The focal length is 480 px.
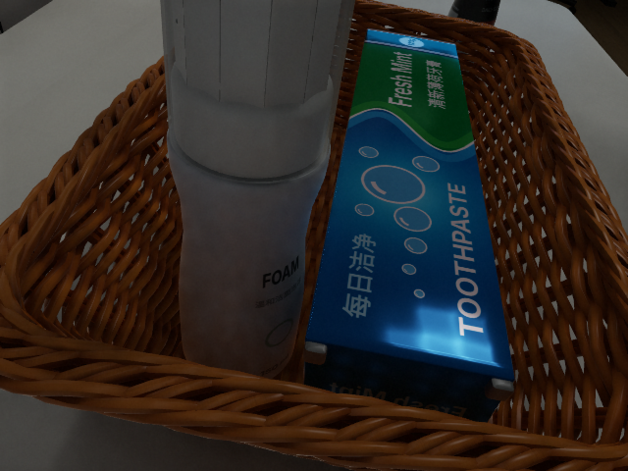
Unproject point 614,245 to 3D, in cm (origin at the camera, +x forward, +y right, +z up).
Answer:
(16.3, 10.3, -0.4)

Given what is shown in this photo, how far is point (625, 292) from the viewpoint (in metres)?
0.145

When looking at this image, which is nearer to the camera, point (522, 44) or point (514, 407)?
point (514, 407)

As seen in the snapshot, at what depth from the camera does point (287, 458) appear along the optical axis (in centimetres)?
18.4

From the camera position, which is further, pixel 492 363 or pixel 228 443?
pixel 228 443

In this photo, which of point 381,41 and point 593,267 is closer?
point 593,267

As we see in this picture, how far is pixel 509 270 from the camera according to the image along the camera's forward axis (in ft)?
0.674

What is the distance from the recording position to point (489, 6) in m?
0.441

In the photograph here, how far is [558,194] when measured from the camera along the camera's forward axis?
0.197m

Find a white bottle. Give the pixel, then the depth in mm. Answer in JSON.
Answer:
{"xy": [245, 283], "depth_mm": 141}

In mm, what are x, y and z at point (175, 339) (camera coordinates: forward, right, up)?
(193, -56, -42)

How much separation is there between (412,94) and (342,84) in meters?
0.102

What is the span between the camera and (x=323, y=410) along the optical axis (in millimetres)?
105

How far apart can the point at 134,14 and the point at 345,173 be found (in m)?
0.388

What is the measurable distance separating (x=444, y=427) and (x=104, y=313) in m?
0.109

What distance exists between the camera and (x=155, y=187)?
0.193 m

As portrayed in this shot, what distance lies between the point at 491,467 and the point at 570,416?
2.08 inches

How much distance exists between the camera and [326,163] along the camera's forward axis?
12.6 cm
